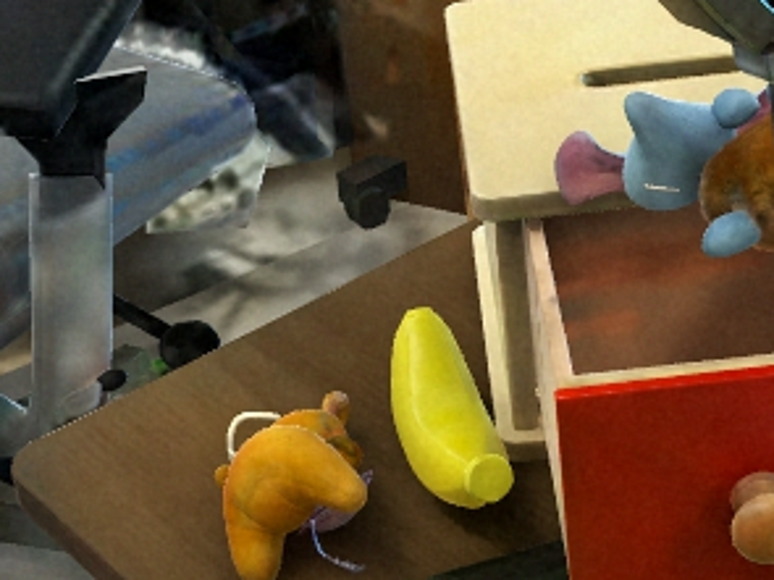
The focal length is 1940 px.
the orange plush toy at <261, 510> to the banana at <457, 471> straight line (cm)	7
the banana at <457, 471> width (real) (cm)	3
